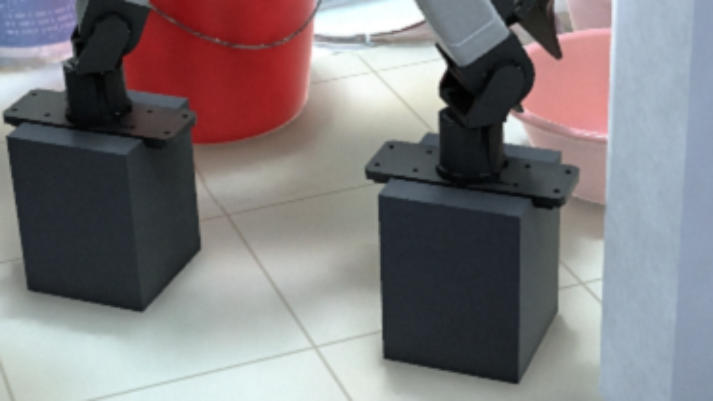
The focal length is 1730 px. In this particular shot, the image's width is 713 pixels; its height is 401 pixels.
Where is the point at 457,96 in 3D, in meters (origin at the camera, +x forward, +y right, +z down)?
(1.649, 0.097, -0.100)

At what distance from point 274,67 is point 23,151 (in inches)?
17.50

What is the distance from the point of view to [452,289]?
1.652 meters

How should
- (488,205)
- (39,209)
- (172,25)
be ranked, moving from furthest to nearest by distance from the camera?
(172,25), (39,209), (488,205)

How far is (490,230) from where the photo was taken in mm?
1605

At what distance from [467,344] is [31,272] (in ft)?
1.608

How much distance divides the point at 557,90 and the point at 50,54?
2.384 feet

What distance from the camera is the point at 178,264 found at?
1.878 m

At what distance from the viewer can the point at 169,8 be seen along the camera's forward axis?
80.41 inches

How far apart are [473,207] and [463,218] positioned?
14mm

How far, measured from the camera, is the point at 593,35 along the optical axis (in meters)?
2.130

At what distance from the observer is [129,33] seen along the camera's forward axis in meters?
1.725

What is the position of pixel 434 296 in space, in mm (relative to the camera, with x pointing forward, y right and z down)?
(1664, 75, 93)

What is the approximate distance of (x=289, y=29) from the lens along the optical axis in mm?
2120

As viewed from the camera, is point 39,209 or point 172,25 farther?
point 172,25

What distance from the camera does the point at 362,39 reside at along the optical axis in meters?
2.417

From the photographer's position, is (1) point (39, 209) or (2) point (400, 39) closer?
(1) point (39, 209)

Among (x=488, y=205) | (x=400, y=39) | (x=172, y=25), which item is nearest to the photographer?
(x=488, y=205)

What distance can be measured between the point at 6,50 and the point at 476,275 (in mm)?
995

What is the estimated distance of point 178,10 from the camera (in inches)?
80.40

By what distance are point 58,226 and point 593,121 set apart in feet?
2.315

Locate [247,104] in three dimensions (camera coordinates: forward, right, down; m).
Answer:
(2.133, -0.135, -0.119)
